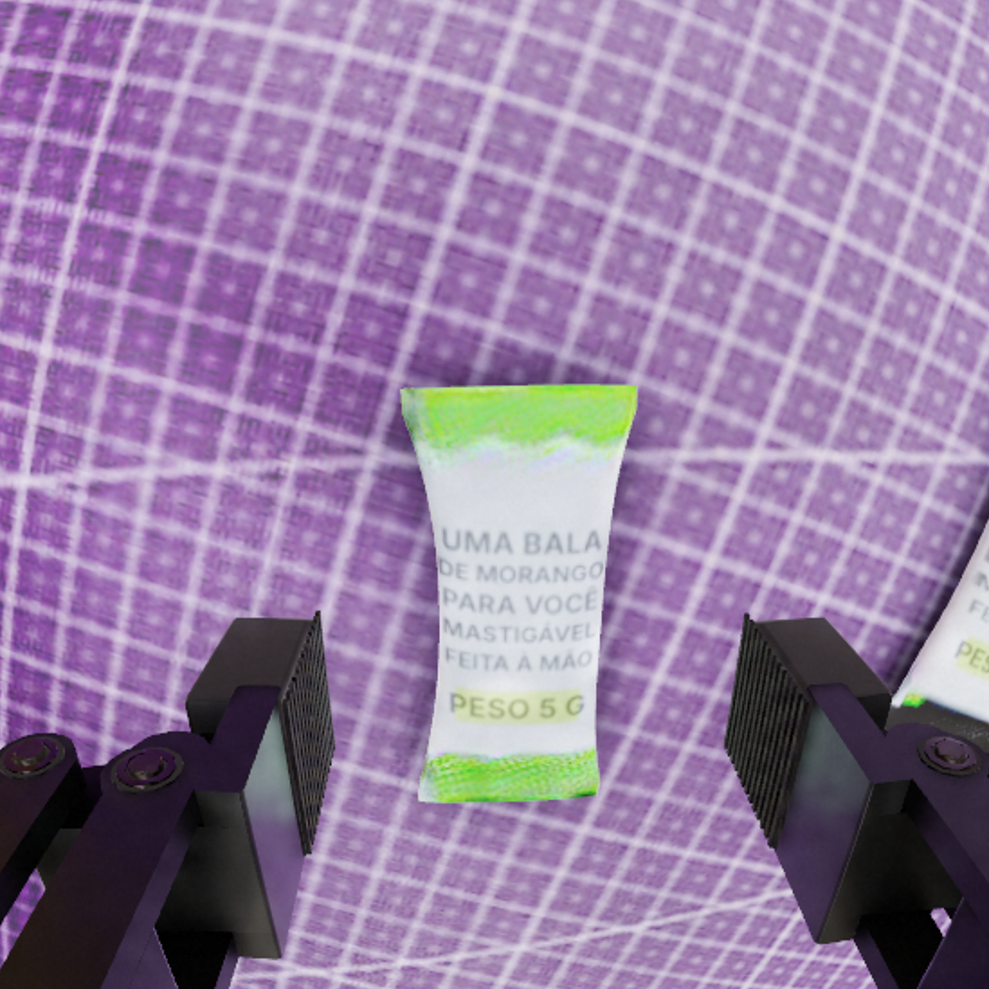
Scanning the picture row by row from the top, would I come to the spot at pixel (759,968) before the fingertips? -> nope
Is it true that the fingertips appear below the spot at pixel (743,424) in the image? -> yep
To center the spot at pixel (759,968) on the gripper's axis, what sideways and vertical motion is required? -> right: 5.2 cm / down: 8.5 cm
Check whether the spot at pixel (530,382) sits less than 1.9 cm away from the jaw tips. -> nope
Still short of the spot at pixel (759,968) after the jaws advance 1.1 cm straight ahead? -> yep
